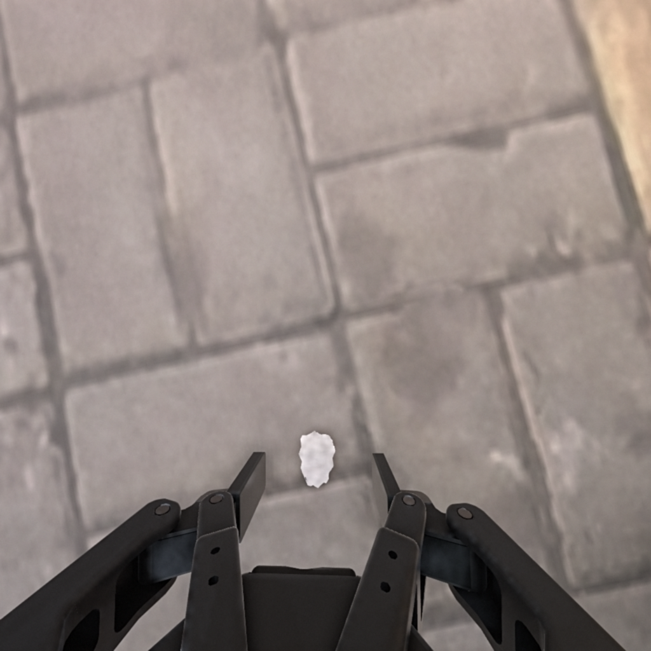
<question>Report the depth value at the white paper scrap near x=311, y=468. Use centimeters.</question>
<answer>15.0 centimeters.</answer>
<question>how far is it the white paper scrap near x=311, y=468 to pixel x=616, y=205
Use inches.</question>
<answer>10.3 inches.</answer>
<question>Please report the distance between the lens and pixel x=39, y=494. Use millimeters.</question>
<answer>157 millimeters.</answer>
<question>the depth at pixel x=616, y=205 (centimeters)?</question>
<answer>15.2 centimeters.</answer>
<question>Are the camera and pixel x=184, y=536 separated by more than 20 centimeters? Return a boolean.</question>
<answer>False</answer>
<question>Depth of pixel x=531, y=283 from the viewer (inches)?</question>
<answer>6.0 inches.</answer>
